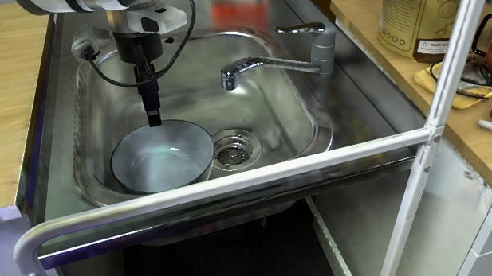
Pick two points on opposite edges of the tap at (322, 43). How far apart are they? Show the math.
Real size: about 10.8 cm
Endpoints: (320, 77), (325, 20)
Size in pixels = sqrt((325 - 320)^2 + (77 - 20)^2) = 57 px
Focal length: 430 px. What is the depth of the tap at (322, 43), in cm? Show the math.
Depth = focal length * real size / size in pixels = 430 * 10.8 / 57 = 81.5 cm
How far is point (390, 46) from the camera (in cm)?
87.4
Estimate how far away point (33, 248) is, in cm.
46.9
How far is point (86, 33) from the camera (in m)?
0.681
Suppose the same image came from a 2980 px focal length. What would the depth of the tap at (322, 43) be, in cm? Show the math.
Depth = focal length * real size / size in pixels = 2980 * 10.8 / 57 = 564.6 cm
